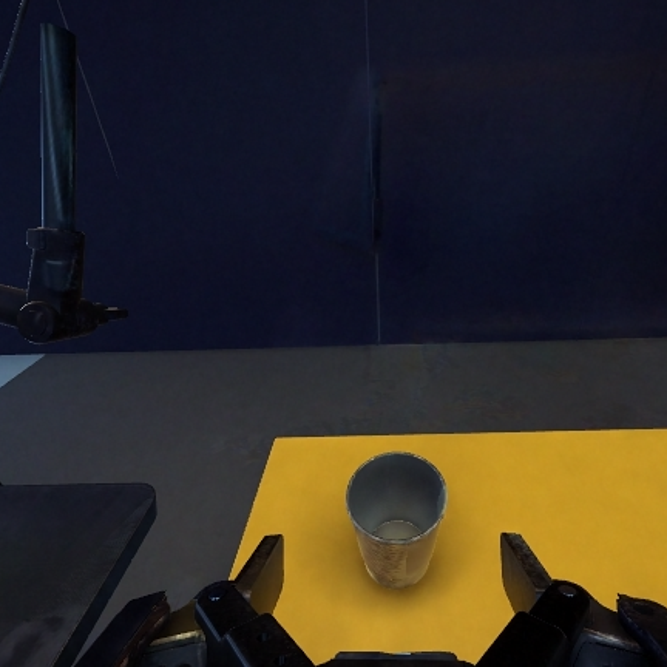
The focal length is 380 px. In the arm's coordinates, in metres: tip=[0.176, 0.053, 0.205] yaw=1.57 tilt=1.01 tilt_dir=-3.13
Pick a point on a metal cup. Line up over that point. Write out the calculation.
Metal cup: at (406, 507)
Spot straight below the gripper: (394, 656)
Error right in the image ≈ 0.010 m
Error up in the image ≈ 0.084 m
Image right, in the arm's axes = (cos(yaw), sin(yaw)) = (cos(1.57), sin(1.57)) = (0.001, 1.000)
Image up, in the arm's axes = (-sin(yaw), cos(yaw)) = (-1.000, 0.001)
Move = error right · image right + error up · image up = 0.010 · (0.001, 1.000) + 0.084 · (-1.000, 0.001) = (-0.084, 0.010) m
New position = tip + move = (0.176, 0.053) + (-0.084, 0.010) = (0.092, 0.063) m
Distance to move = √((-0.084)² + 0.010²) = 0.085 m
Already lined up (within 0.02 m)? 0.085 ≥ 0.02, so no
